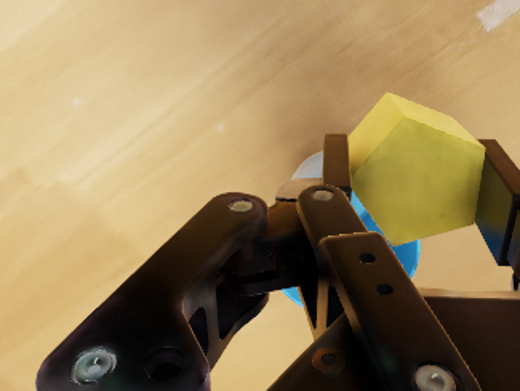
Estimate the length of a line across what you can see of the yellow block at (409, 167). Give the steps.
Actual size ~ 5.0 cm
Opposite edges: (361, 120), (467, 225)
Size in the image = sqrt((467 - 361)**2 + (225 - 120)**2) = 149 px
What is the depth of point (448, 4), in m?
0.303
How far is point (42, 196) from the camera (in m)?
0.340
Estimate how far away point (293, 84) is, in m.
0.318
